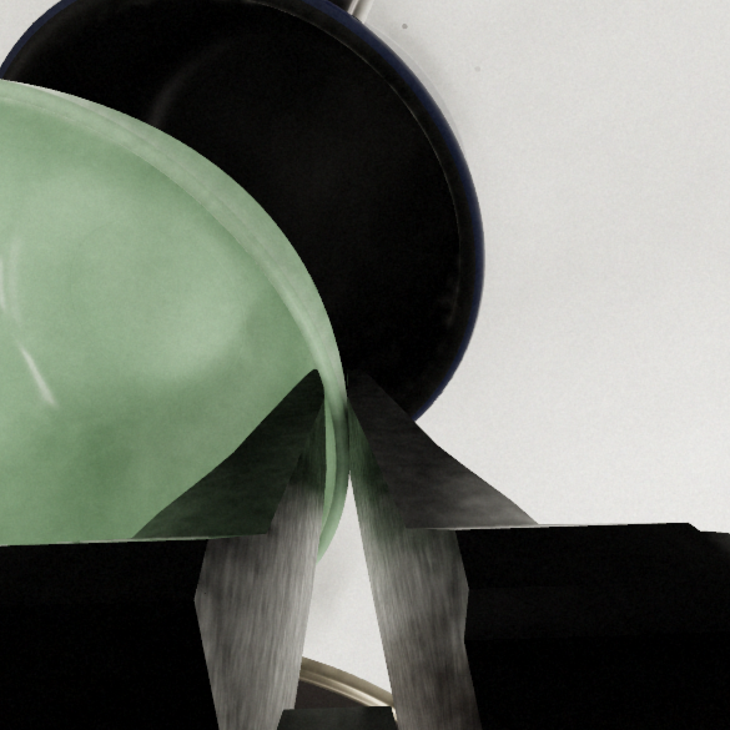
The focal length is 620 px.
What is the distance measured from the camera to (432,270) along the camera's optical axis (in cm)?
25.9

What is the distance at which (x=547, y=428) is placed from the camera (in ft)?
0.980

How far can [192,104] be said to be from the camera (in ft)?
0.800

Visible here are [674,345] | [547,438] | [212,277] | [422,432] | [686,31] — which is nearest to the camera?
[422,432]

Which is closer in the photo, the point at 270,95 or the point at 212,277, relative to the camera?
the point at 212,277

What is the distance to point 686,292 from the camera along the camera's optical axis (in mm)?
253

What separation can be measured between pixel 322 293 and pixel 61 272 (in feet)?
0.431

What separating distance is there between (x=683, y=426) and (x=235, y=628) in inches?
10.67

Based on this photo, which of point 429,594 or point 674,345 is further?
point 674,345

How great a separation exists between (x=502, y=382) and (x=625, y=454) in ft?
0.225

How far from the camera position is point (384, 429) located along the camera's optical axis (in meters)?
0.099

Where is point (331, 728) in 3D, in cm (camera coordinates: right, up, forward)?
(-0.3, -3.0, 5.4)

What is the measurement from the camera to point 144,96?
23.9cm

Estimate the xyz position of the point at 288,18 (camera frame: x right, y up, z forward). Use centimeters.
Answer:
(-2.8, 12.7, 21.7)

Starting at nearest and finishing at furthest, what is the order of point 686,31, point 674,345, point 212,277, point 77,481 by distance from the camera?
1. point 212,277
2. point 77,481
3. point 686,31
4. point 674,345

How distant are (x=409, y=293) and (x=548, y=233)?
2.44 inches

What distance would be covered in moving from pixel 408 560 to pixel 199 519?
0.026 metres

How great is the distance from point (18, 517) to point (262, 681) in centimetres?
12.1

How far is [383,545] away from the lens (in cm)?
9.2

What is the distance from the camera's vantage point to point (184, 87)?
240mm

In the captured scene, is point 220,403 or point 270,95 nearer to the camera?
point 220,403

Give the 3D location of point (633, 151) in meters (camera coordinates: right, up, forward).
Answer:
(0.100, 0.080, 0.229)

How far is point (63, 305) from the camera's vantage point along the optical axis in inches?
6.61
